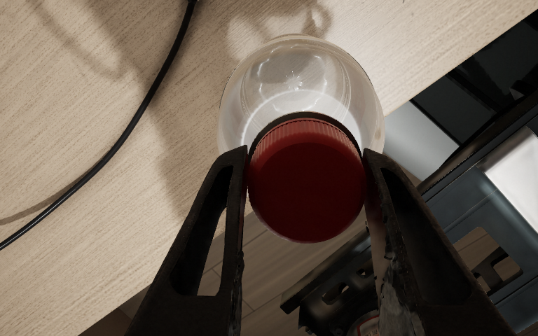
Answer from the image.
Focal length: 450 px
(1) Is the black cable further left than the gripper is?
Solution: yes
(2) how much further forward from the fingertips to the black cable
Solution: 17.9 cm
